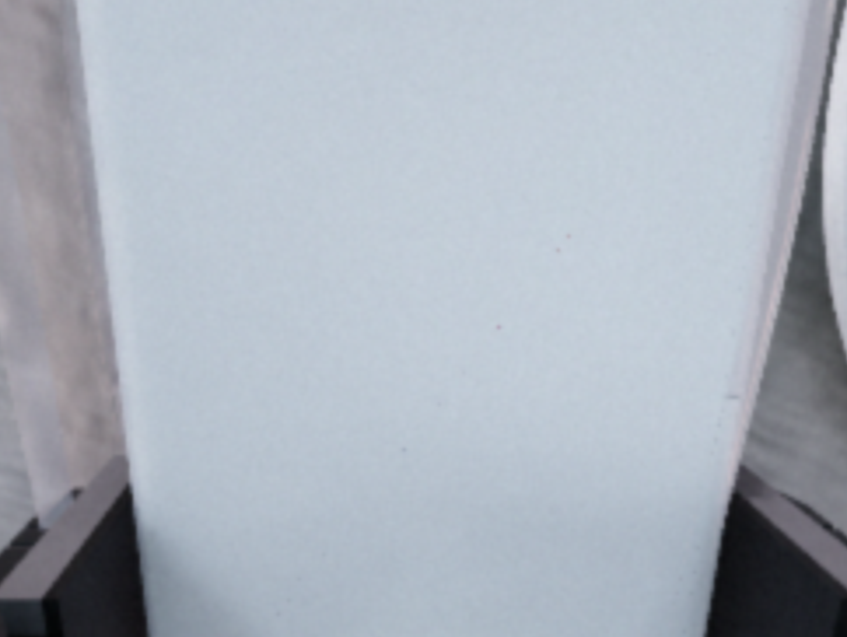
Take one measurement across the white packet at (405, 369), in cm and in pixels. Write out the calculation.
True size ~ 8.6 cm
Opposite edges: (18, 413), (772, 329)
Size in the image = sqrt((772 - 18)**2 + (413 - 329)**2) = 759 px
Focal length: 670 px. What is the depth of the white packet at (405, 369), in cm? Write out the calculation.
Distance from the camera = focal length * true size / size in the image = 670 * 8.6 / 759 = 7.6 cm
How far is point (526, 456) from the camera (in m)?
0.079
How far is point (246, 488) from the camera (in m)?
0.080
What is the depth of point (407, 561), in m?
0.083
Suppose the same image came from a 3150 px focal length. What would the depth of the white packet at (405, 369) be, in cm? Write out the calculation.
Distance from the camera = focal length * true size / size in the image = 3150 * 8.6 / 759 = 35.7 cm
